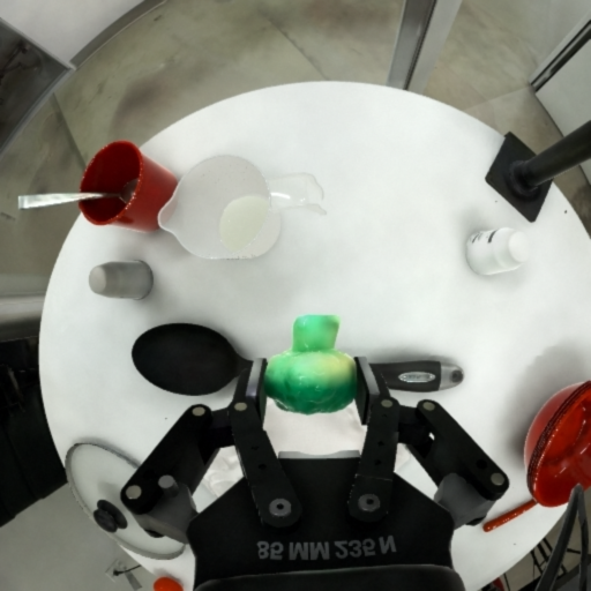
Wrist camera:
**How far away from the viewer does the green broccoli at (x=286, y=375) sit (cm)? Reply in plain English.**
The distance from the camera to the green broccoli at (x=286, y=375) comes out to 14.0 centimetres.

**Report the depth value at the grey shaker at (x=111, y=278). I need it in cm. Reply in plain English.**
The range from the camera to the grey shaker at (x=111, y=278) is 24.6 centimetres.

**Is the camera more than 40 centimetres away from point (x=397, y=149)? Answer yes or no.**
No.

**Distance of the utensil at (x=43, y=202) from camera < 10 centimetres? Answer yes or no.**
No.

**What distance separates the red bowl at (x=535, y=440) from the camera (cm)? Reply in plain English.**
The scene depth at the red bowl at (x=535, y=440) is 21.7 centimetres.

